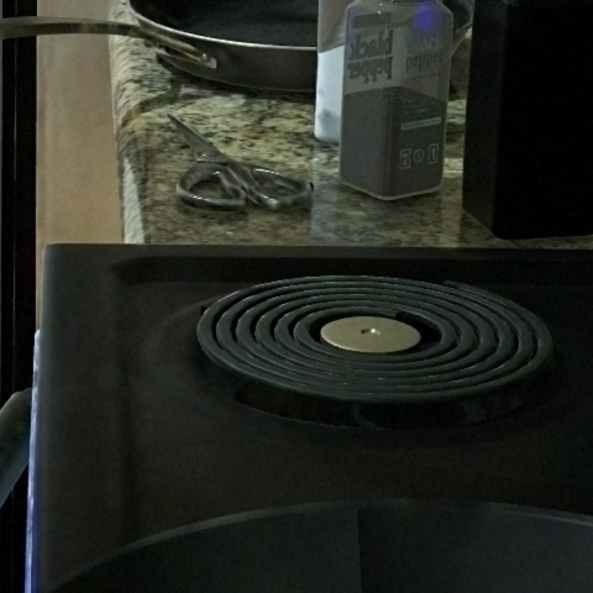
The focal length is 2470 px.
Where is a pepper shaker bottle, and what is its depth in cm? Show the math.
Pixel: (394, 41)
Endpoints: (342, 96), (448, 101)
Size in pixels = sqrt((448 - 342)**2 + (101 - 96)**2) = 106 px
Real size ~ 6.9 cm
Distance from the camera = focal length * real size / size in pixels = 2470 * 6.9 / 106 = 160.8 cm
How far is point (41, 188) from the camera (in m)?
2.168
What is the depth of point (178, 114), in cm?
178.5
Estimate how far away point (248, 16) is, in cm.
204.7
